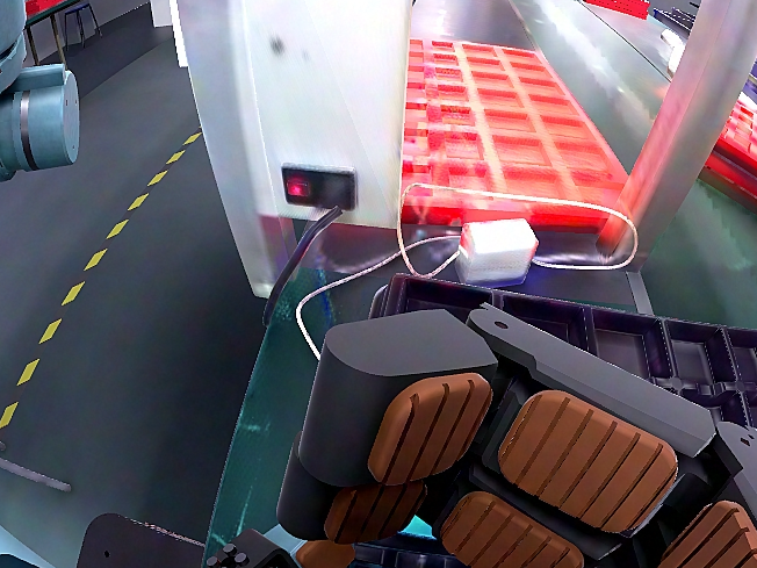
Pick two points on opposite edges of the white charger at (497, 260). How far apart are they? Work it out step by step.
True size ≈ 5.7 cm
Edges: (494, 220), (499, 286)
Apparent size = √((499 - 494)² + (286 - 220)²) = 66 px
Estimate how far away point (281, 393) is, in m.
0.264
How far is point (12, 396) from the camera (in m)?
0.783
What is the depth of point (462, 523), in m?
0.062
